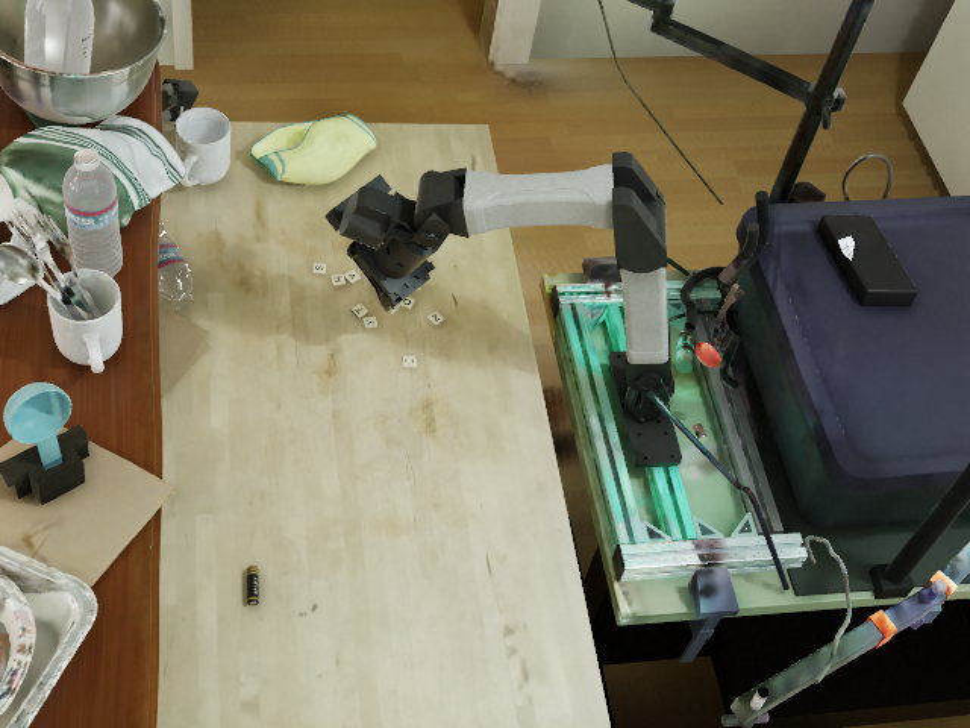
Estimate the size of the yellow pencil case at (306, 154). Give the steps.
True span ~ 19.4 cm
Edge pixels: (259, 165), (375, 138)
Span in pixels = sqrt((375 - 259)**2 + (165 - 138)**2) = 119 px
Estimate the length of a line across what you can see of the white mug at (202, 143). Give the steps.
True span ~ 11.5 cm
Edge pixels: (202, 108), (202, 184)
Span in pixels = 184 - 108 = 76 px
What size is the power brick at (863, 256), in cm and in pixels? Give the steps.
True span ~ 16.1 cm
Edge pixels: (838, 215), (894, 306)
Span in pixels = sqrt((894 - 838)**2 + (306 - 215)**2) = 107 px
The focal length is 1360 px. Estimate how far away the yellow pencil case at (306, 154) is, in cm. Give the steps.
Distance from the camera = focal length * true span / span in pixels = 1360 * 19.4 / 119 = 221.7 cm
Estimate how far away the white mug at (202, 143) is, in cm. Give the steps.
Distance from the camera = focal length * true span / span in pixels = 1360 * 11.5 / 76 = 205.8 cm
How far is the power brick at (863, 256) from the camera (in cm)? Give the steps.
Distance from the camera = focal length * true span / span in pixels = 1360 * 16.1 / 107 = 204.6 cm
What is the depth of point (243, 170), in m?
2.12
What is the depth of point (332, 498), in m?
1.79
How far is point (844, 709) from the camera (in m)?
2.49
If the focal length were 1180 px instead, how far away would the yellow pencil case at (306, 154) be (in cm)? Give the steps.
Distance from the camera = focal length * true span / span in pixels = 1180 * 19.4 / 119 = 192.4 cm
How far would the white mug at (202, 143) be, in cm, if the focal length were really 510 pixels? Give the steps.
Distance from the camera = focal length * true span / span in pixels = 510 * 11.5 / 76 = 77.2 cm
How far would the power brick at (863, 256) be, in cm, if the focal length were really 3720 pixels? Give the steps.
Distance from the camera = focal length * true span / span in pixels = 3720 * 16.1 / 107 = 559.7 cm
